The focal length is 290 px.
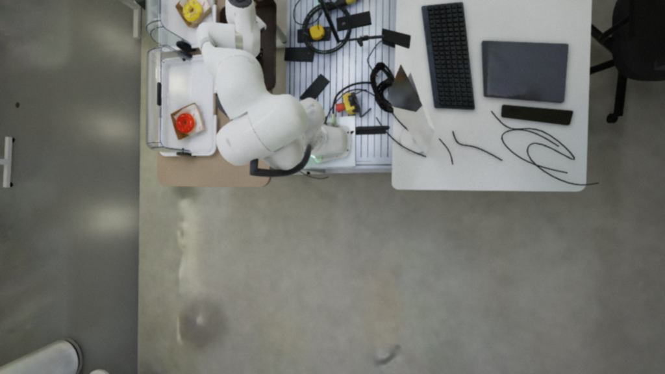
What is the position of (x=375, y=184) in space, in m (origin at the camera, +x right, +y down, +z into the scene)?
(0.302, -0.021, 2.040)

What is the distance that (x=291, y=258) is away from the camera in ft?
7.192

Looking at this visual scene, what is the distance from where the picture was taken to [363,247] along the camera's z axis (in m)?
2.059

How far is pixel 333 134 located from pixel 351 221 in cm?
99.3

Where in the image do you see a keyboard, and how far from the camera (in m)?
[451,41], 1.147 m

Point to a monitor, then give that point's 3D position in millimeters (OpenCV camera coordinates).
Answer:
[411,104], at (216, -227, 787)

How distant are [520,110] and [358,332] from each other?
1.737m

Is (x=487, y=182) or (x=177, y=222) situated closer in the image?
(x=487, y=182)

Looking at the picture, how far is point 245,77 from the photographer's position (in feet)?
2.043

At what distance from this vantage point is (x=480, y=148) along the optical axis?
1136 mm

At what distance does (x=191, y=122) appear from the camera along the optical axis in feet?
4.280

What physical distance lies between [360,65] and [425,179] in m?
0.588

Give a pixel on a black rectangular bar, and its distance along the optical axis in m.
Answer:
[520, 113], 1.095 m

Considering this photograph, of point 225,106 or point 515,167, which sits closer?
point 225,106

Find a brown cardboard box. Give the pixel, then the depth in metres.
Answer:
(180,136), 1.337 metres

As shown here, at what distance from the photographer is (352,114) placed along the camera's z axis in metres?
1.304

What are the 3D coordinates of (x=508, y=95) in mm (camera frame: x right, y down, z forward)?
(671, -348, 1098)

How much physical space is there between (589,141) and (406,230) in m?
1.210

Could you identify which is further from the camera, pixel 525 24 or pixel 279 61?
pixel 279 61

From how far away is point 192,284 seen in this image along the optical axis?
240.3cm

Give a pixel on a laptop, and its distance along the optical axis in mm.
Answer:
[518, 60], 1090 mm

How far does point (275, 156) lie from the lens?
0.723 metres
